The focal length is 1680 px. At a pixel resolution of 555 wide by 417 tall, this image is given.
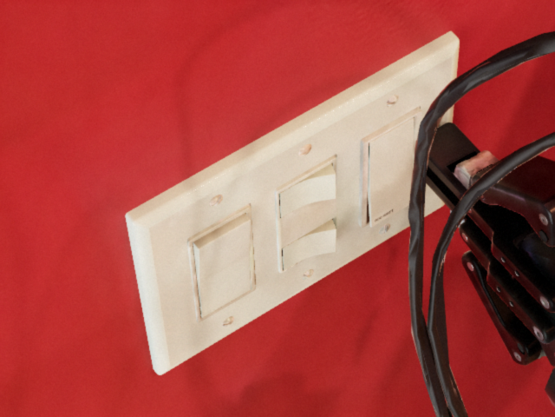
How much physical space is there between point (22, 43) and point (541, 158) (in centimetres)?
24.4

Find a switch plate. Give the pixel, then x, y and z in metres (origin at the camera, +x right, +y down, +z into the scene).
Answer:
[175, 277], at (-0.044, 0.030, 0.725)

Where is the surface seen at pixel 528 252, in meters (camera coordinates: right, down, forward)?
(0.107, 0.019, 0.717)

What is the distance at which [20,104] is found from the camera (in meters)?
0.599

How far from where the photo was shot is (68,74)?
60.4cm

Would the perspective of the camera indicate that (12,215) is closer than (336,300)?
Yes

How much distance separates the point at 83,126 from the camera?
2.064 ft

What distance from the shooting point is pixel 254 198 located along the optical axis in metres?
0.719

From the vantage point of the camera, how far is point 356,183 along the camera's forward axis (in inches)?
30.01

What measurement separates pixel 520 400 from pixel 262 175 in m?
0.435

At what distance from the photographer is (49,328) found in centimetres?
70.7

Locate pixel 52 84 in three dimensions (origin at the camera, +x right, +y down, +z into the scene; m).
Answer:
(-0.081, -0.044, 0.602)

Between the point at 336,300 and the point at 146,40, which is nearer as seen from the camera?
the point at 146,40

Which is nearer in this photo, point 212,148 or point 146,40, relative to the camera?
point 146,40

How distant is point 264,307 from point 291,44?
6.40 inches

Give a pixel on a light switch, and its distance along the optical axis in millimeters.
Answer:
(388, 161), 759 millimeters

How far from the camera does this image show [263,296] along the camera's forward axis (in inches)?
30.81

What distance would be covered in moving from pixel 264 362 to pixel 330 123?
0.174 meters

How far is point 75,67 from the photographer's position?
0.603 metres
